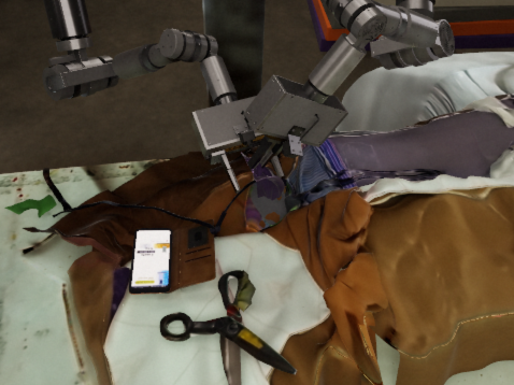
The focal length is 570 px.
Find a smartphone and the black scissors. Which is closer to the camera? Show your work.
Smartphone: at (166, 260), depth ≈ 118.2 cm
Black scissors: at (230, 323), depth ≈ 105.1 cm
Comparison: 105.1 < 118.2
Closer to the camera: black scissors
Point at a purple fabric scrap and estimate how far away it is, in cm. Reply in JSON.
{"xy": [263, 181], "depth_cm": 105.0}
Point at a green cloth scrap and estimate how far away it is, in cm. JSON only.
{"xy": [46, 203], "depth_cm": 128.1}
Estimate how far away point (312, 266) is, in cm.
114.0
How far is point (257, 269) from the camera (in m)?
1.198
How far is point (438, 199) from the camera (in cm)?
113.4
